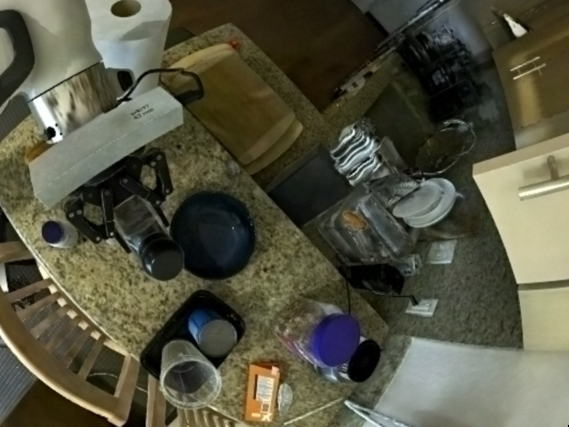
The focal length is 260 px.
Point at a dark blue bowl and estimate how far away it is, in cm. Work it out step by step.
Position in the image: (211, 219)
Opposite edges: (197, 193), (232, 276)
Apparent size = √((232 − 197)² + (276 − 193)²) = 90 px
Actual size ≈ 18.0 cm
Depth = focal length × actual size ÷ apparent size = 260 × 18.0 ÷ 90 = 52.0 cm
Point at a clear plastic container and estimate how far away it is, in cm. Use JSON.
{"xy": [192, 369], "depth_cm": 44.4}
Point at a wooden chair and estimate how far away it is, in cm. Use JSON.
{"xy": [41, 362], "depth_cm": 29.3}
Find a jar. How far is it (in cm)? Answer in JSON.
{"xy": [296, 332], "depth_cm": 48.3}
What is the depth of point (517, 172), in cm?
16.6
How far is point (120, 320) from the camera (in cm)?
43.4
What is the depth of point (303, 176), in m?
0.639
